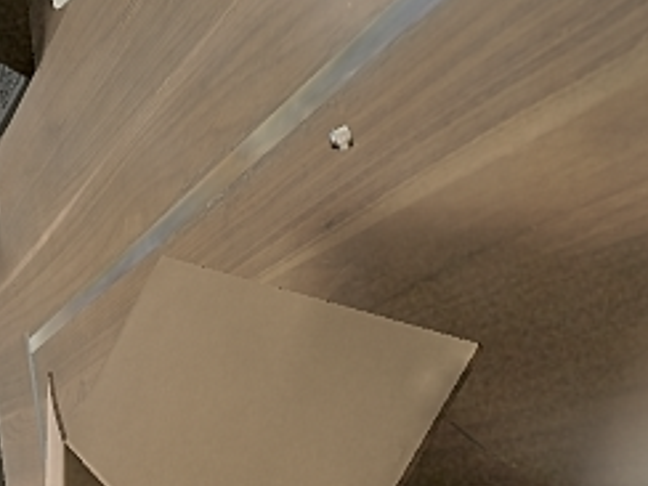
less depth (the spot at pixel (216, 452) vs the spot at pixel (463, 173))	The spot at pixel (216, 452).
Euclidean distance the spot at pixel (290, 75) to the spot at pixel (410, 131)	104 millimetres.
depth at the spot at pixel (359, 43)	376 millimetres.
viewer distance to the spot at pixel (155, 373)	313 millimetres.
